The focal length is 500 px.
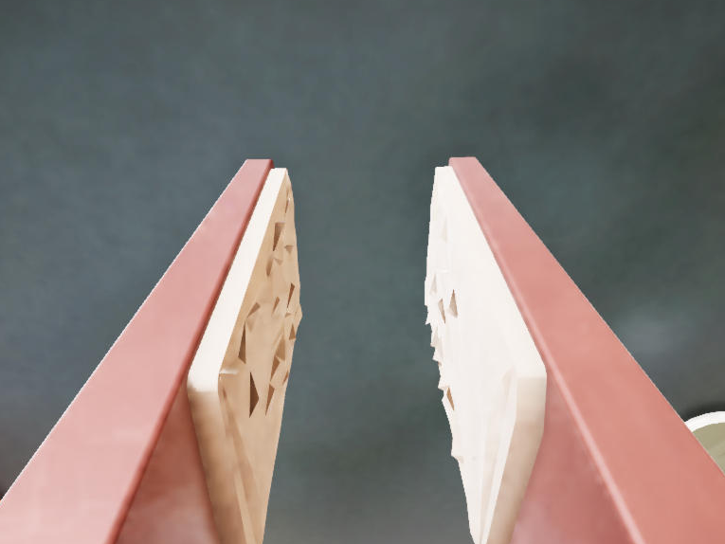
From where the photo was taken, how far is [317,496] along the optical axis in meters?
0.230

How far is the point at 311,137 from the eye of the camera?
14.0 centimetres

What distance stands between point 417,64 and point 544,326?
0.111 m

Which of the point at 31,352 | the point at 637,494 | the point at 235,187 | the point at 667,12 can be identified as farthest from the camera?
the point at 31,352

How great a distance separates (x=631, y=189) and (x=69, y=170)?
0.167 meters

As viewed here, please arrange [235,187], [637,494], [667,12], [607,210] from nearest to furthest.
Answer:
[637,494] < [235,187] < [667,12] < [607,210]

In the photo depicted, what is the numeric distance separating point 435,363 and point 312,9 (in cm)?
12.6

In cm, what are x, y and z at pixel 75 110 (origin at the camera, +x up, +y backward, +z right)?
(4.4, -13.4, -7.7)

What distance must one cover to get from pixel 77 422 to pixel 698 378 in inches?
8.86

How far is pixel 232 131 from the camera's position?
13.9 cm

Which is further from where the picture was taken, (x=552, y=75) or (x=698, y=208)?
(x=698, y=208)

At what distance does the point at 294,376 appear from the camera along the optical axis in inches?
7.47

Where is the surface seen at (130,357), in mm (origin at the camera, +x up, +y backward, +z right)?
(-6, -33, -15)

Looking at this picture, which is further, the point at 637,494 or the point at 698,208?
the point at 698,208

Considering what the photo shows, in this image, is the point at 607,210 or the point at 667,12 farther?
the point at 607,210

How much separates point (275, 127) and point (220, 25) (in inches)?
1.12

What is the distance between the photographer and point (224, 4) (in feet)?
0.398

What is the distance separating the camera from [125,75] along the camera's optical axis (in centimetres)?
13.0

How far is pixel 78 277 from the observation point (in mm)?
164

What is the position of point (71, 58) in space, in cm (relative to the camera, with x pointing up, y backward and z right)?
(5.5, -12.7, -7.4)

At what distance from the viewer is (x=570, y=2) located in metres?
0.123

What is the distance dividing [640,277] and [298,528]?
0.188 meters

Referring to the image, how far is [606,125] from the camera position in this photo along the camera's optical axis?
0.459 ft
